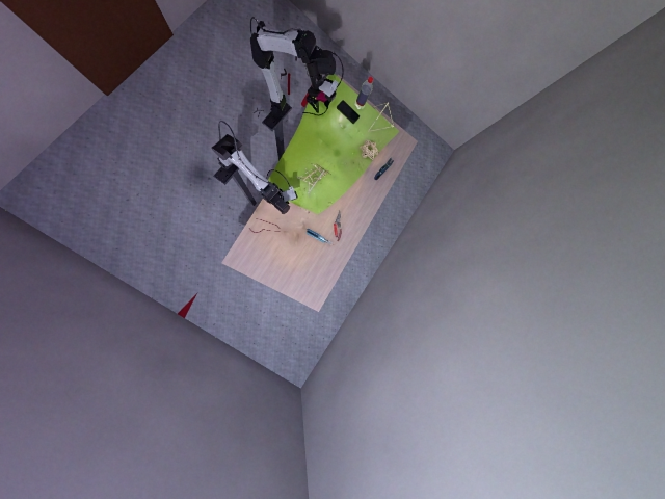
- What distance is pixel x=300, y=482 from the camera at? Roughly is fine. Reply in plain English.
- About 1.12 m from the camera.
- What distance is pixel x=478, y=232 from the camera at? Roughly is fine. Reply in plain English.
- About 1.23 m from the camera.
- What distance is pixel x=390, y=402 from the camera at? Roughly is fine. Reply in plain English.
- About 1.01 m from the camera.
- What distance is pixel x=646, y=323 from the camera at? Roughly is fine. Reply in plain English.
- About 0.51 m from the camera.
